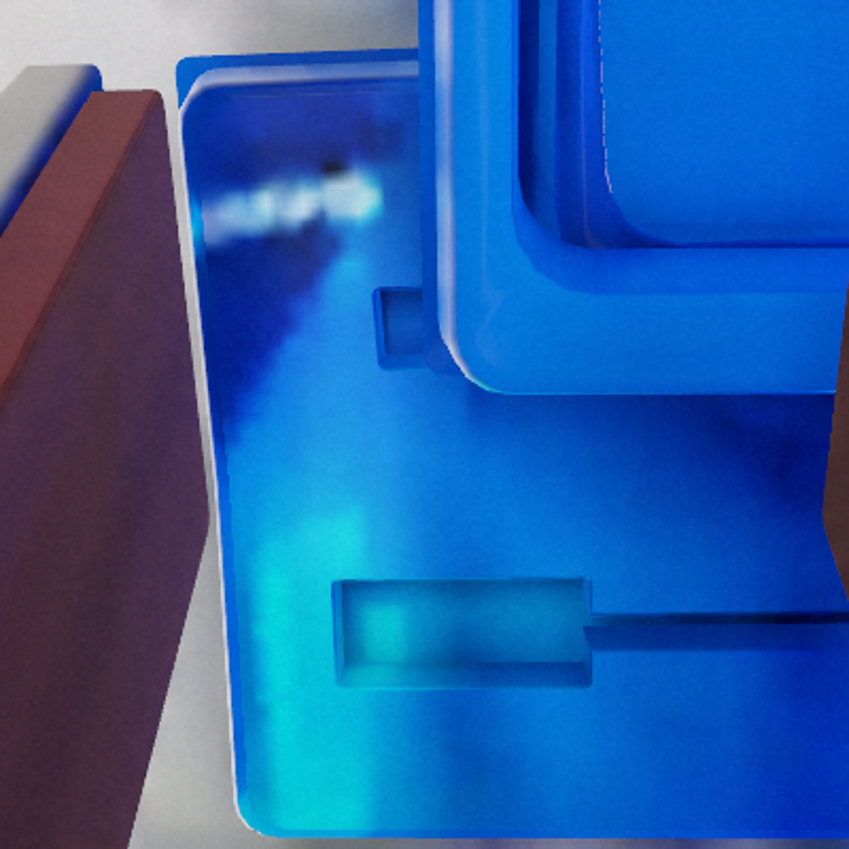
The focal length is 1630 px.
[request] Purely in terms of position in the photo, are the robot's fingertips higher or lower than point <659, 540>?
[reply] higher
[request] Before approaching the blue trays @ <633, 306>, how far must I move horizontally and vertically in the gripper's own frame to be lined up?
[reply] 1.2cm right and 2.5cm down
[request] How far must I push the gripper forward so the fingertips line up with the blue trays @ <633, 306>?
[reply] 5.3cm
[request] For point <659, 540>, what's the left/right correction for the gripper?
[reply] 2.2cm right
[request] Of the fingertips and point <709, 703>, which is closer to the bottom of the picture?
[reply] point <709, 703>
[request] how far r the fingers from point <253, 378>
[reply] 11.5cm
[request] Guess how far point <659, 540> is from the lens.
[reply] 19.3cm
